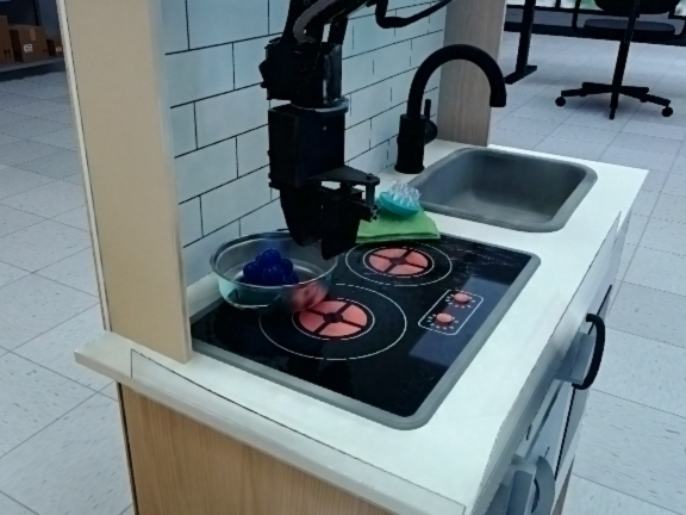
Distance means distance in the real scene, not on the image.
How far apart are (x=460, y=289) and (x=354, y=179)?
158 millimetres

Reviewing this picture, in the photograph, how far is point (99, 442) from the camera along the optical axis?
1.36 m

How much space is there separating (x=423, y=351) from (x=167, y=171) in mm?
209

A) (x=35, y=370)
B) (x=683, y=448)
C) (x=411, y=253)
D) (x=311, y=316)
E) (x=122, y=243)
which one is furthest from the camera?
(x=35, y=370)

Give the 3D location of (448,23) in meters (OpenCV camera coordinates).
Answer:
(0.138, -0.306, 0.893)

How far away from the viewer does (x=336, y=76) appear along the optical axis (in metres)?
0.44

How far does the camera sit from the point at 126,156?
0.40 meters

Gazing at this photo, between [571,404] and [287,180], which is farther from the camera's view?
[571,404]

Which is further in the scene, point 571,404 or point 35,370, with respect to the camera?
point 35,370

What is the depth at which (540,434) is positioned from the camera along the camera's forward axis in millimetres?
567

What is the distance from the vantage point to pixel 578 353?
58.0 centimetres

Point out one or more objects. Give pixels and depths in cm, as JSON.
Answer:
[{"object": "turquoise brush", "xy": [403, 202], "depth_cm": 65.8}]

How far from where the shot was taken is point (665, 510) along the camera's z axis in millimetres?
1256

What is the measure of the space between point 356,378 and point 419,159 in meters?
0.43

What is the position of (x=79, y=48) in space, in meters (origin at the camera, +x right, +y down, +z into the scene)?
(-0.155, -0.123, 0.394)

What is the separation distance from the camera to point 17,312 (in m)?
1.80

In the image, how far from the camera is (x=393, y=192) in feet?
2.18

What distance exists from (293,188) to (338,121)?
0.198 feet
